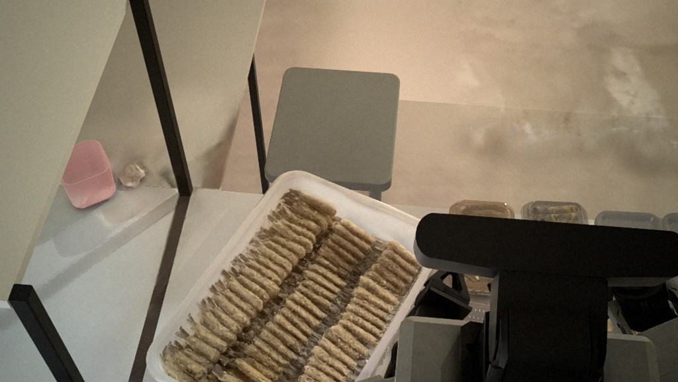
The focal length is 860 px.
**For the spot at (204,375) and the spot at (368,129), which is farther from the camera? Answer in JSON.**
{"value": "spot at (368,129)"}

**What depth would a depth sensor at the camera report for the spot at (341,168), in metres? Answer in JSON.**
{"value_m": 2.08}

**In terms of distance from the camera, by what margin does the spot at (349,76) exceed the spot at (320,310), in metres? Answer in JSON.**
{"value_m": 0.85}

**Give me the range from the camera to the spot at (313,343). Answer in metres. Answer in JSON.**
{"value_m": 1.40}

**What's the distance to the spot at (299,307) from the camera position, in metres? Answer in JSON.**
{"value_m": 1.41}

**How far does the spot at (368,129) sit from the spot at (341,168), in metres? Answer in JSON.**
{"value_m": 0.14}

